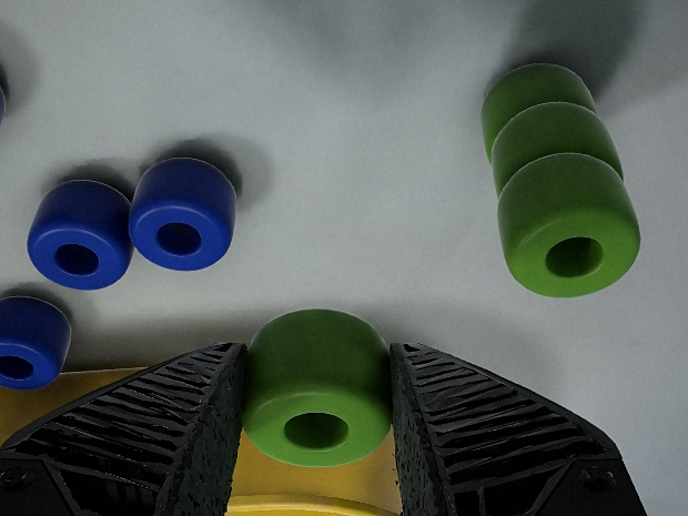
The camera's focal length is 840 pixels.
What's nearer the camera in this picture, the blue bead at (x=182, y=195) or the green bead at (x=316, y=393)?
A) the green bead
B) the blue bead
A
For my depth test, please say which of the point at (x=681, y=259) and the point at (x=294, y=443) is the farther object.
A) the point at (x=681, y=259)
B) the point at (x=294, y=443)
A
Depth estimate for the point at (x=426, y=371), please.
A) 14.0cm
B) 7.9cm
A
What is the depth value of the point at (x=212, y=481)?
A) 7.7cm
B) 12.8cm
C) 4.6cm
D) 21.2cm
B
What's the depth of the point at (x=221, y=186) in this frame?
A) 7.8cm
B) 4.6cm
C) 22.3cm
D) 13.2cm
C
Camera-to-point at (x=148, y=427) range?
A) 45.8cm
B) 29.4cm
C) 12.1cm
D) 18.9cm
C
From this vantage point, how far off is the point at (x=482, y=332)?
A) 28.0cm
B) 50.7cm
A
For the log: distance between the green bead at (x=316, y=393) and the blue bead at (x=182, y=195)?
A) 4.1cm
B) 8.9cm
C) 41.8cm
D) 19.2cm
B
